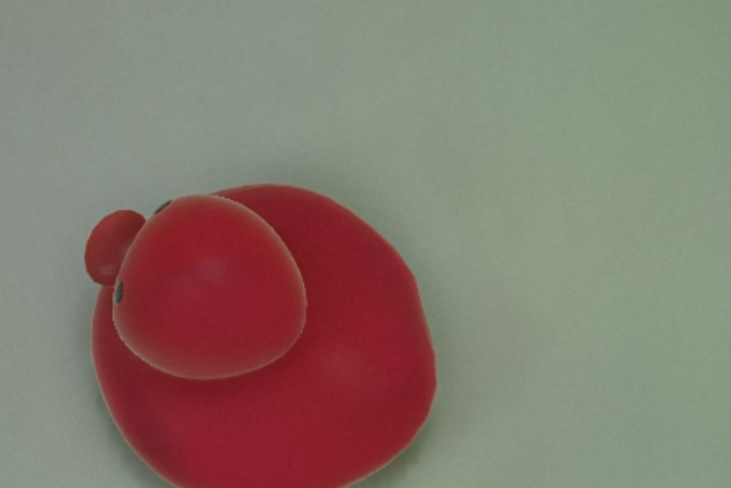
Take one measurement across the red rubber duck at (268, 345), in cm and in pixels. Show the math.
Actual span ≈ 5.0 cm
Edge pixels: (97, 380), (424, 315)
Span in pixels = √((424 - 97)² + (380 - 315)²) = 333 px
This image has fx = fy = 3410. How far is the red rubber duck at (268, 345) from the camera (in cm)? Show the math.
Distance from the camera = focal length × actual span / span in pixels = 3410 × 5.0 / 333 = 51.2 cm
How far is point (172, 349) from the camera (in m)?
0.484
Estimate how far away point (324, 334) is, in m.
0.500
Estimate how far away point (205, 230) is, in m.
0.480
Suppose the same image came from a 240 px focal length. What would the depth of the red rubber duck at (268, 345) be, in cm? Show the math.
Distance from the camera = focal length × actual span / span in pixels = 240 × 5.0 / 333 = 3.6 cm
